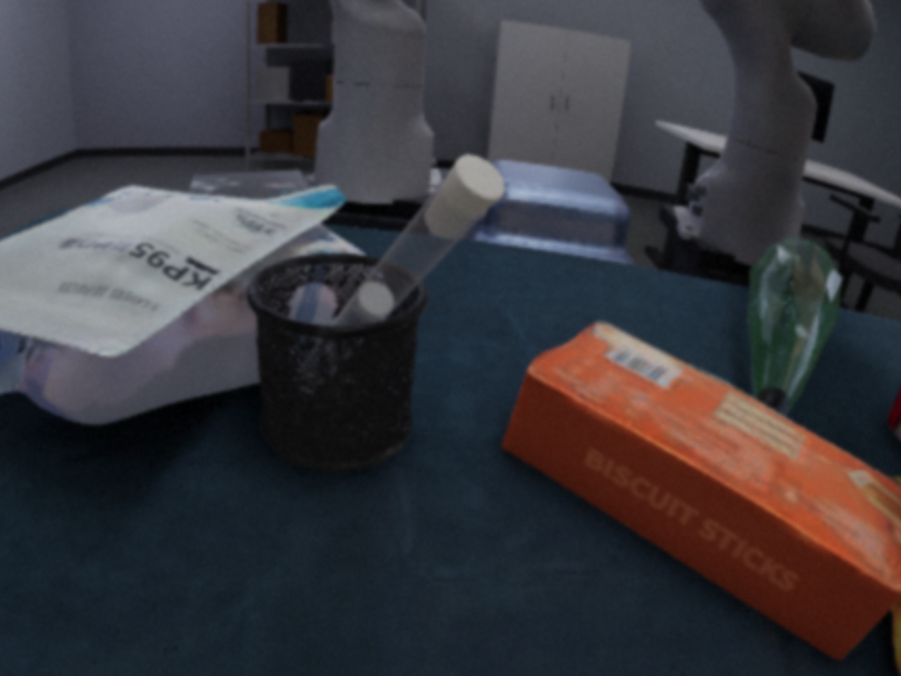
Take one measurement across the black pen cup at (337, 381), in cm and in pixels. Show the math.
True size: about 12.0 cm
Opposite edges: (337, 253), (337, 472)
Size in the image = 472 - 253 = 219 px
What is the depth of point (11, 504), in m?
0.24
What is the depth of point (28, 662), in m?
0.17
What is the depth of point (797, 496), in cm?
19.2
